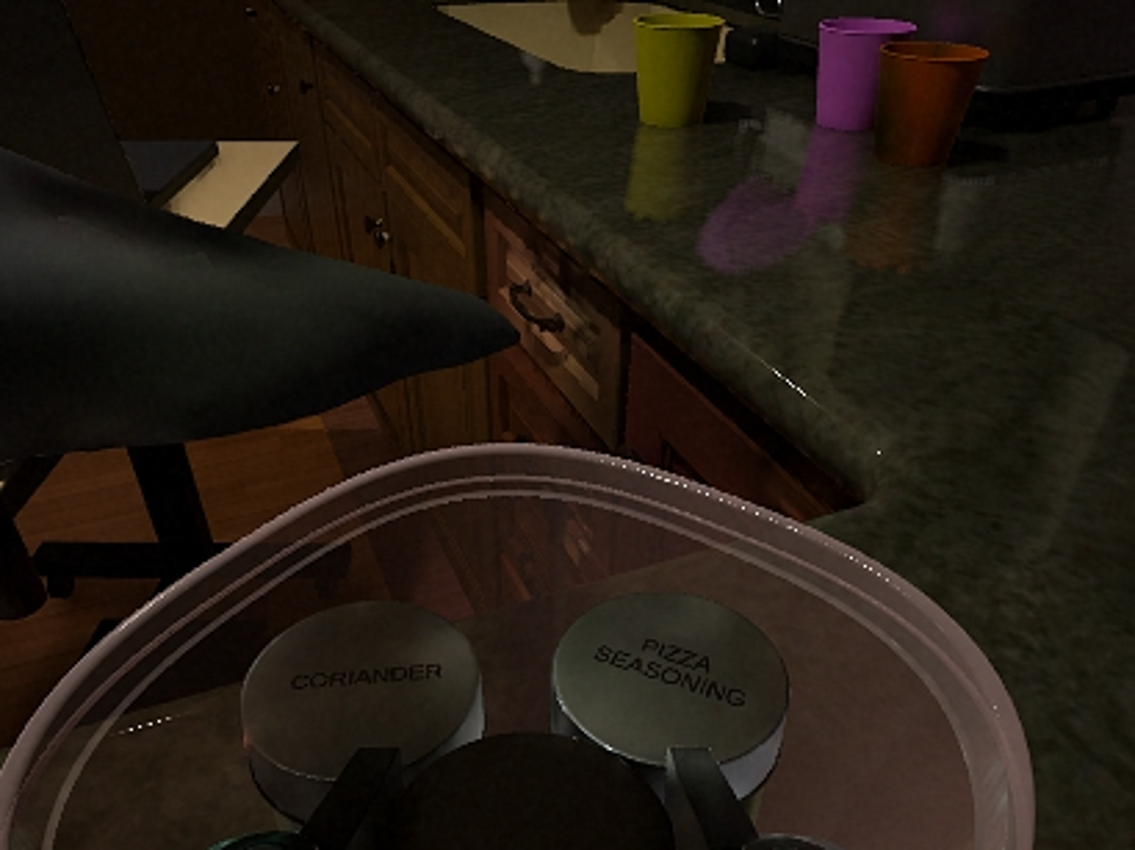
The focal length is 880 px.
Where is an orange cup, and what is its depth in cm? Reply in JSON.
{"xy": [906, 125], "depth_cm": 70.5}
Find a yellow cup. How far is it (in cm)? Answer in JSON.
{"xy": [679, 87], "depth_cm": 80.7}
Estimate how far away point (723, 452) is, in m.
0.54
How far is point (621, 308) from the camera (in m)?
0.65
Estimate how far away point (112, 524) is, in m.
1.85
